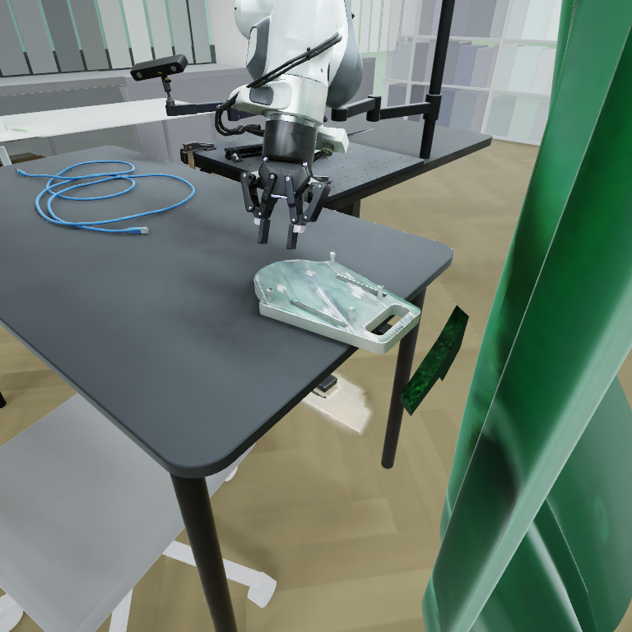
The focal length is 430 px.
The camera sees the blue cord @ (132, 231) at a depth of 90.8 centimeters.
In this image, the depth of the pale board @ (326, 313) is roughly 64.7 centimeters.
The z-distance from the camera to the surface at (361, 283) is 72.0 centimeters.
